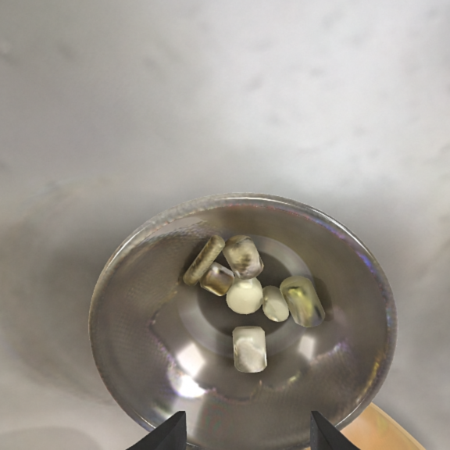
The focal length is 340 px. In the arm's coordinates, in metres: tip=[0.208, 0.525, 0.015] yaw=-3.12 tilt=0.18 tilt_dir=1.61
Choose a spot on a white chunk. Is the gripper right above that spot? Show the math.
White chunk: at (255, 355)
Spot straight below the gripper: (253, 304)
Offset right in the image ≈ 0.002 m
Offset up in the image ≈ -0.022 m
Image right, in the arm's axes = (cos(yaw), sin(yaw)) = (cos(-3.12), sin(-3.12)) = (-1.000, -0.022)
Image up, in the arm's axes = (-sin(yaw), cos(yaw)) = (0.022, -1.000)
Move = offset right · image right + offset up · image up = 0.002 · (-1.000, -0.022) + (-0.022) · (0.022, -1.000) = (-0.002, 0.022) m
New position = tip + move = (0.208, 0.525) + (-0.002, 0.022) = (0.206, 0.547) m
Length of the move = √((-0.002)² + 0.022²) = 0.022 m
Lined up (within 0.02 m)? 0.022 ≥ 0.02, so no
